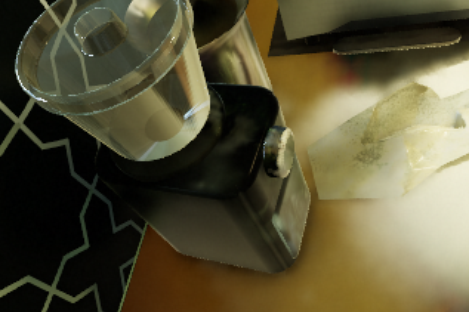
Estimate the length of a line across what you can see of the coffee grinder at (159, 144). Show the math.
Physical size ≈ 13.5 cm
Endpoints: (109, 187), (230, 84)
Size in the image = √((230 - 109)² + (187 - 84)²) = 159 px
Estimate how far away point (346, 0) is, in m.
0.536
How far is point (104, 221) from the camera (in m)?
0.471
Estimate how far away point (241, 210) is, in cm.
35.7
